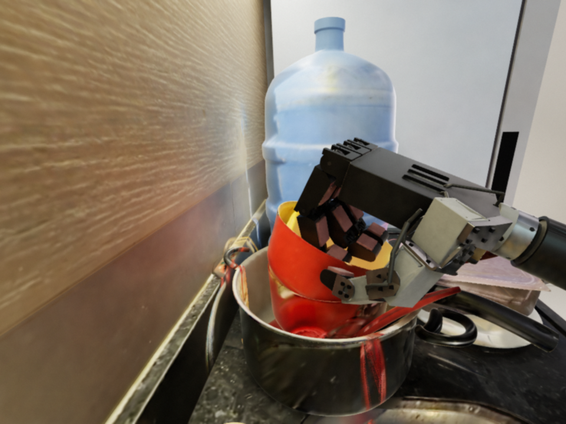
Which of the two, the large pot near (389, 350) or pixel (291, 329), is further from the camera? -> Pixel (291, 329).
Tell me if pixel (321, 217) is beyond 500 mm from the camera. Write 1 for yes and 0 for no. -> 0
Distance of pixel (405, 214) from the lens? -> Around 232 mm.
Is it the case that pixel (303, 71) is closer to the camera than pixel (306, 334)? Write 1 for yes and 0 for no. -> 0
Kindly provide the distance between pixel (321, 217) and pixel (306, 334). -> Around 149 mm.
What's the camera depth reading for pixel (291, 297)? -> Around 329 mm.
